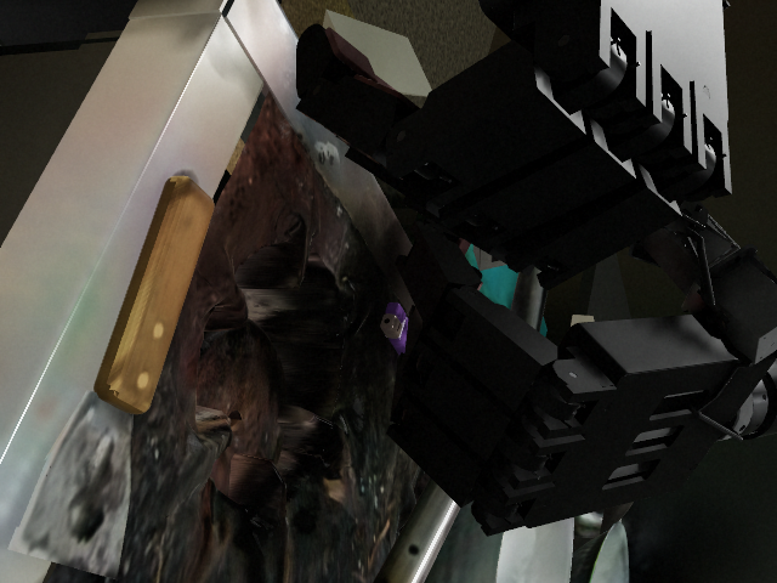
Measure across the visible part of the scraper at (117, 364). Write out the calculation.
Physical size ~ 18.0 cm
Edge pixels: (62, 564), (170, 177)
Size in the image = sqrt((170 - 62)**2 + (564 - 177)**2) = 402 px
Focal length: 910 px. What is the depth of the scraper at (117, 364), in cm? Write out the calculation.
Distance from the camera = focal length * physical size / size in the image = 910 * 18.0 / 402 = 40.7 cm
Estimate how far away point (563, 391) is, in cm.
39.9
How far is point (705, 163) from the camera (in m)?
0.307
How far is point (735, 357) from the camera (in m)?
0.465
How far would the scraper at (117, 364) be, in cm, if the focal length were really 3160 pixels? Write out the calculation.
Distance from the camera = focal length * physical size / size in the image = 3160 * 18.0 / 402 = 141.5 cm
